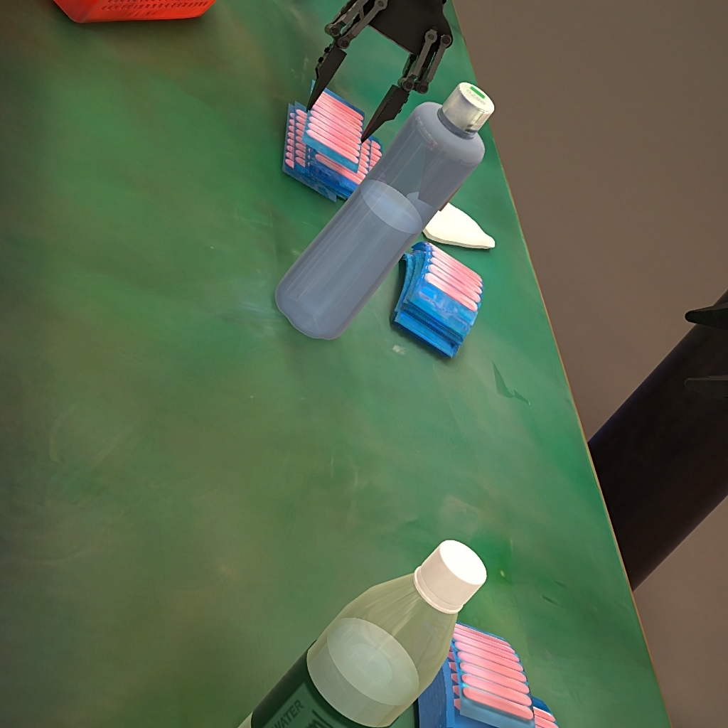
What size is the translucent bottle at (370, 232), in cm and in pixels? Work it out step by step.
Actual span ≈ 20.4 cm
Endpoints: (296, 328), (455, 125)
Span in pixels = √((455 - 296)² + (328 - 125)²) = 258 px
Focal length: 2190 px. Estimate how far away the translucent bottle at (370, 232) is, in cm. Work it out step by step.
Depth = focal length × actual span / span in pixels = 2190 × 20.4 / 258 = 173.2 cm
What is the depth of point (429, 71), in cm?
187.4
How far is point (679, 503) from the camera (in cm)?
201.8
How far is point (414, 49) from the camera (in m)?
1.873
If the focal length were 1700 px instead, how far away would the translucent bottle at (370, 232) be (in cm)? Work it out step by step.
Depth = focal length × actual span / span in pixels = 1700 × 20.4 / 258 = 134.4 cm
